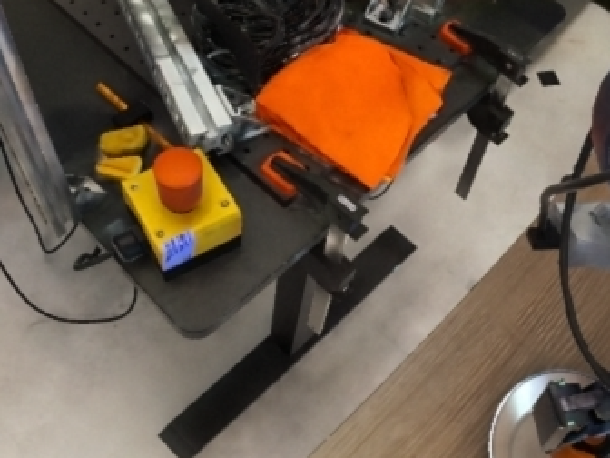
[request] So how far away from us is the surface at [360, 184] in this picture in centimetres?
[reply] Roughly 65.4 centimeters
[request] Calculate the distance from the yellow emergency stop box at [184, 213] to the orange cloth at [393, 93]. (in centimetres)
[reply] Roughly 24.7 centimeters
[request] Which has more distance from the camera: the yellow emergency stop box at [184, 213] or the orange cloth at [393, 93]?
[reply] The orange cloth
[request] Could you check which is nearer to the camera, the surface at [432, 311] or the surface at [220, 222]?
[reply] The surface at [220, 222]
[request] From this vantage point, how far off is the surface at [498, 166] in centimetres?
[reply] Roughly 155.0 centimeters
